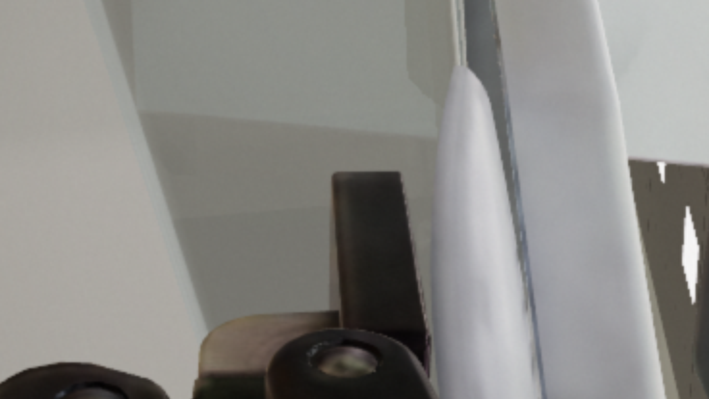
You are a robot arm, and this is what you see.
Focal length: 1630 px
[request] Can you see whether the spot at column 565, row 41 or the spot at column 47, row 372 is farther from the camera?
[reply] It's the spot at column 565, row 41.
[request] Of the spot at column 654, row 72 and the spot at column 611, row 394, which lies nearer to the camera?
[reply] It looks like the spot at column 611, row 394 is nearer.
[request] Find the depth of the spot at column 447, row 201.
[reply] Its depth is about 7.0 inches.
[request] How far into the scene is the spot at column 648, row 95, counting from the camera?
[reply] Roughly 23.4 inches from the viewpoint.
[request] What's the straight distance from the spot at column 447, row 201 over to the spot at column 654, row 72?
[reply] My estimate is 17.1 inches.
